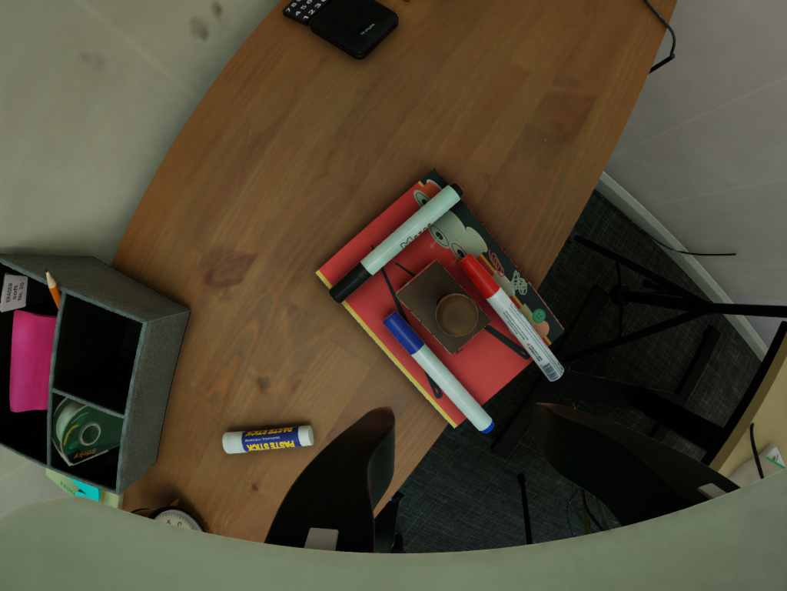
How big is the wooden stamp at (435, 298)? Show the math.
True size ≈ 6.4 cm
Edges: (415, 276), (471, 338)
Size in pixels = √((471 - 415)² + (338 - 276)²) = 84 px
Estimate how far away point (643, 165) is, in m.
0.798
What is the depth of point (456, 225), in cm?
30.4
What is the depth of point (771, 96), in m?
0.344
